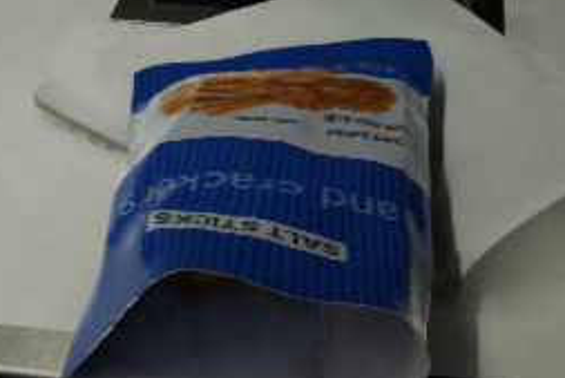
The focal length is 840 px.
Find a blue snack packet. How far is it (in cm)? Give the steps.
Location: (345, 345)
Edge pixels: (103, 248), (433, 248)
Size in the image = 433 - 103 = 330 px
Physical size: about 9.5 cm
Depth = focal length * physical size / size in the image = 840 * 9.5 / 330 = 24.2 cm
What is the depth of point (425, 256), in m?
0.244
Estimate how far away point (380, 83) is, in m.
0.311
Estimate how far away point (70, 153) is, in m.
0.338
